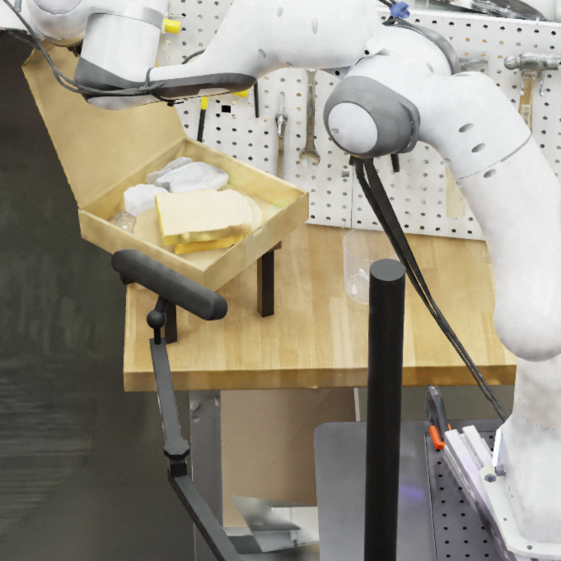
- What depth does the camera see the dark stand at (264, 306) at? No need to be exact.
- Roughly 3.3 metres.
- At what distance from the camera does the spot at (205, 225) appear? No need to be exact.
- Somewhere near 3.2 metres.
- the camera and the spot at (135, 142) less than 6 metres apart? Answer yes or no.
- yes
- how far away is the spot at (81, 43) from the camera in this shot
No need to be exact.
- 3.0 metres, roughly.
- Tell me how far into the scene the spot at (489, 46) sits, measured from the camera. No need to be exact.
- The camera is 3.3 metres from the spot at (489, 46).
- What's the depth to the spot at (165, 208)? No need to be exact.
- It's 3.2 metres away.
- At what distance from the camera does the spot at (189, 245) appear? No need to be exact.
- About 3.2 metres.
